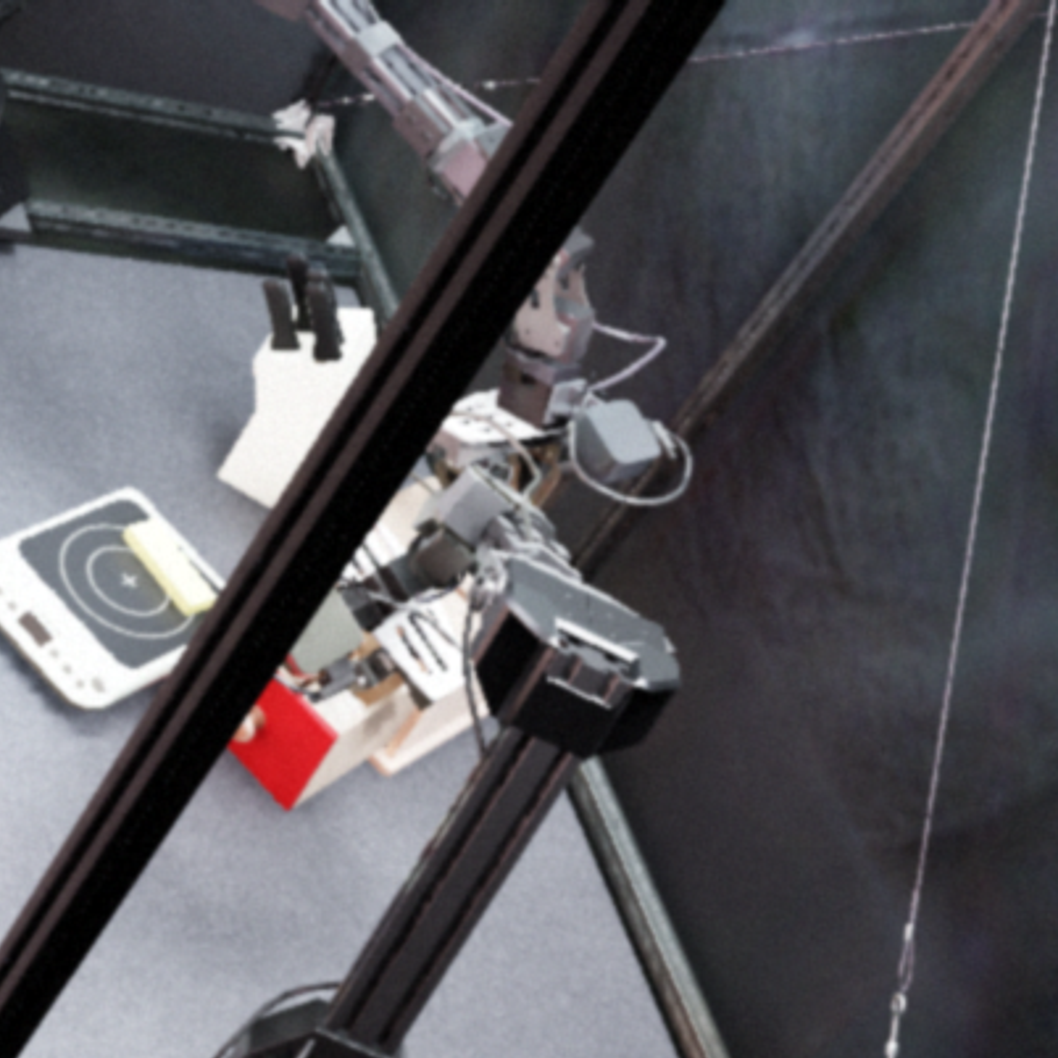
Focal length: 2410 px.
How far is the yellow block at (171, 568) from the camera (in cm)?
175.9
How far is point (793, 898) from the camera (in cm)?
165.5
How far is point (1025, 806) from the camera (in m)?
1.480
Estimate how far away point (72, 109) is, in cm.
210.3
